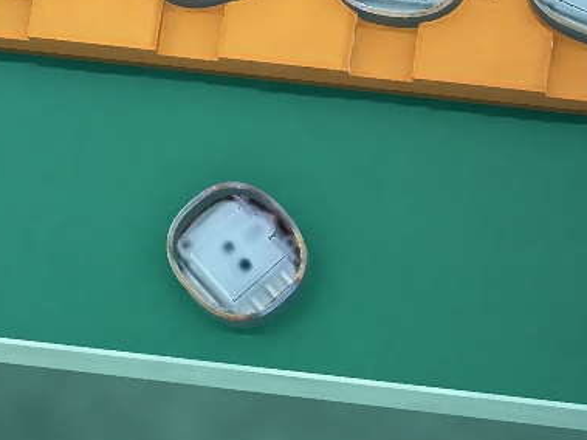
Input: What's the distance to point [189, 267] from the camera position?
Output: about 25.9 inches
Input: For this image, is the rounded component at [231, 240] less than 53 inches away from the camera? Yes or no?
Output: yes
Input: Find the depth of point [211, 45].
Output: about 25.9 inches
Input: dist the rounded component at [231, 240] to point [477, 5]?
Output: about 2.7 inches
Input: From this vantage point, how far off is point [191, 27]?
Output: about 25.9 inches
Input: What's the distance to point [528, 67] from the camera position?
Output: about 25.5 inches
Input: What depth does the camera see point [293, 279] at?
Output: about 25.8 inches
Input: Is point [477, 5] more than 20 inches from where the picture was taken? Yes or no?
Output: yes
